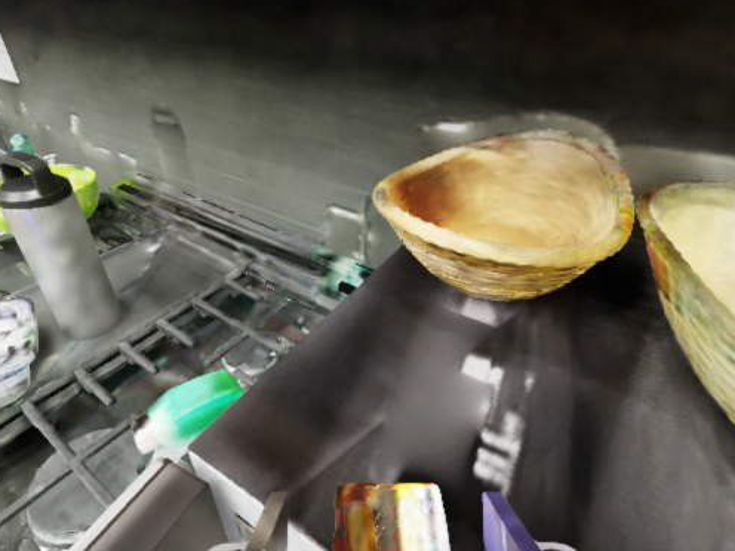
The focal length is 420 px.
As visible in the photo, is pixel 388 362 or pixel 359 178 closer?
pixel 388 362

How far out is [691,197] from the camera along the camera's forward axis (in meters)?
0.309

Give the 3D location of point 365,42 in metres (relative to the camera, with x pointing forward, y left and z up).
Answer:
(0.506, 0.003, 0.287)

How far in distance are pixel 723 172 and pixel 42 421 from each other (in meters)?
0.719

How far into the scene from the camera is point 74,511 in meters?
0.420

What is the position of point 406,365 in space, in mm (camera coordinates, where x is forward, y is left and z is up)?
(251, -23, -52)

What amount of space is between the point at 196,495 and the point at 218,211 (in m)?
0.698

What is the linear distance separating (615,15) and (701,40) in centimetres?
7.0

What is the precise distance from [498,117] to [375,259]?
0.293m

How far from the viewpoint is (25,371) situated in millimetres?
482

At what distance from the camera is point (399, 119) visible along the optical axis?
1.744 feet

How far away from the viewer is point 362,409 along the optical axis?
0.226 meters

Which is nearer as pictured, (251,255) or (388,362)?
(388,362)

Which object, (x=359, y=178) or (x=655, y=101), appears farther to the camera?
(x=359, y=178)

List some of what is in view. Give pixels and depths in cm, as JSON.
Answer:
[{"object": "brown wicker basket", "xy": [463, 205], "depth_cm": 38.7}, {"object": "clear plastic container", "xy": [5, 339], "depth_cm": 47.2}]

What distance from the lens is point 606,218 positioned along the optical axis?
0.994ft

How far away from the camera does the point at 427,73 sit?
48.2 cm

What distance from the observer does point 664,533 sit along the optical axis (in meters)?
0.180
